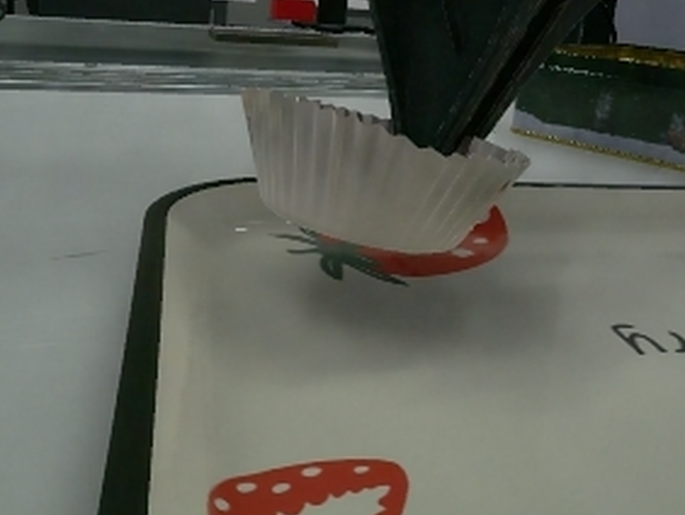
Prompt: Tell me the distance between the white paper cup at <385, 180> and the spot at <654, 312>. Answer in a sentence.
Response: Taking depth into account, the white paper cup at <385, 180> and the spot at <654, 312> are 103 millimetres apart.

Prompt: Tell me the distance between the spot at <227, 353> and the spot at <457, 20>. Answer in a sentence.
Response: Taking depth into account, the spot at <227, 353> and the spot at <457, 20> are 119 millimetres apart.

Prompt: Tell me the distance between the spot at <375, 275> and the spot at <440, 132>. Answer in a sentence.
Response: Taking depth into account, the spot at <375, 275> and the spot at <440, 132> are 48 millimetres apart.

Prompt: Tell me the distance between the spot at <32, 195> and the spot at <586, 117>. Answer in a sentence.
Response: Taking depth into account, the spot at <32, 195> and the spot at <586, 117> are 317 millimetres apart.

